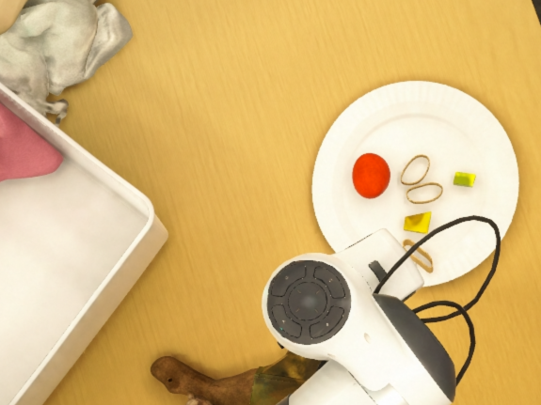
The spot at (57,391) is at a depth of 1.81 m.
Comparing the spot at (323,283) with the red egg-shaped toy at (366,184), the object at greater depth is the red egg-shaped toy at (366,184).
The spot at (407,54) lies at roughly 1.83 m from the camera.
